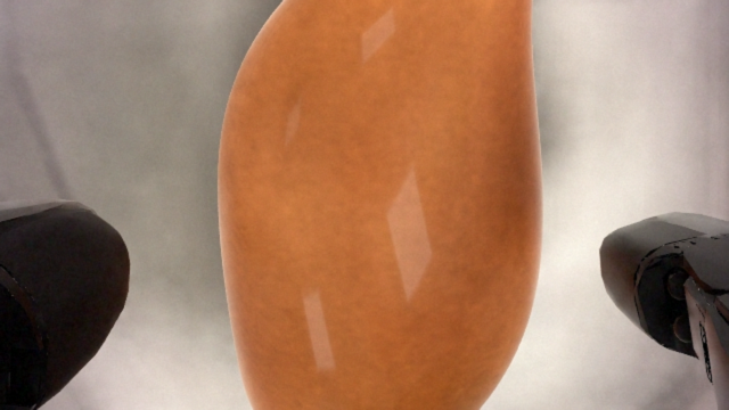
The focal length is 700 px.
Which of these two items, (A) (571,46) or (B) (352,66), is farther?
(A) (571,46)

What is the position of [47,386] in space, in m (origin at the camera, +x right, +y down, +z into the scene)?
(-0.048, 0.027, 0.105)

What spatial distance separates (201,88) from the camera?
162 millimetres

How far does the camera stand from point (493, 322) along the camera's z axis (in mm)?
128

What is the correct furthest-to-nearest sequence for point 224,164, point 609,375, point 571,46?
point 609,375 → point 571,46 → point 224,164

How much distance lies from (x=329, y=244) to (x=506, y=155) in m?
0.034

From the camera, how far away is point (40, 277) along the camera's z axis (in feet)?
0.337

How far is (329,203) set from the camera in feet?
0.383

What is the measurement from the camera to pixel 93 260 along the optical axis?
0.115 meters

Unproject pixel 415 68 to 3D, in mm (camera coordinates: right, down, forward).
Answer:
(8, -22, 113)

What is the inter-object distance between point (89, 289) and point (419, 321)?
0.180ft

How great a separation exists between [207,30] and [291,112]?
52 millimetres

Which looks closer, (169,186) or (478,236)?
(478,236)

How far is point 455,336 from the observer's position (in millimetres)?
125

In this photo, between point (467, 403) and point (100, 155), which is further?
point (100, 155)

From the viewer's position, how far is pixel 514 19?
120mm

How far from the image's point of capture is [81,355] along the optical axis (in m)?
0.113

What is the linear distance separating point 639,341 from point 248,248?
0.399 ft

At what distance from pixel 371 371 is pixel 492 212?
0.036m

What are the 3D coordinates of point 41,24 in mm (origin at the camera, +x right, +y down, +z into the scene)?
(-72, -40, 156)

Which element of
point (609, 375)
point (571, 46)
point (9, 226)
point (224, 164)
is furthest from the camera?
point (609, 375)

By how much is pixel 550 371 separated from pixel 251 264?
0.357ft

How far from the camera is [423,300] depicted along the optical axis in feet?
0.397
